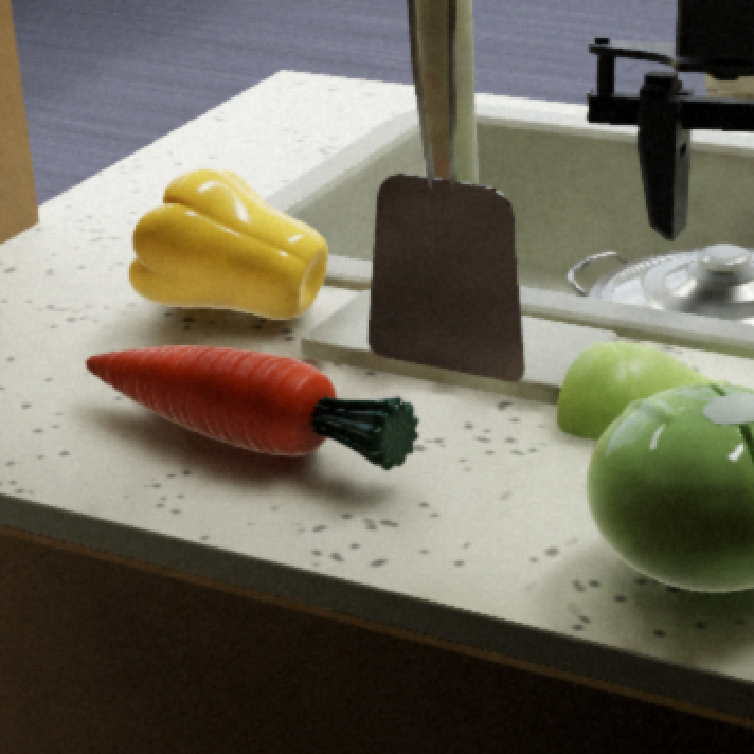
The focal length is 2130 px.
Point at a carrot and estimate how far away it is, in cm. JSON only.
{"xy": [250, 416], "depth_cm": 63.7}
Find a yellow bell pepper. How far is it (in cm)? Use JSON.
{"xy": [214, 246], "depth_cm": 72.3}
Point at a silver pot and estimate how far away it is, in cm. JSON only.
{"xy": [596, 293], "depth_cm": 79.1}
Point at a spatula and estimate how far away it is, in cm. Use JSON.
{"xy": [426, 248], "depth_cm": 54.7}
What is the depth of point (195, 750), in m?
0.641
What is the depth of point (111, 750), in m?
0.661
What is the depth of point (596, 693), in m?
0.550
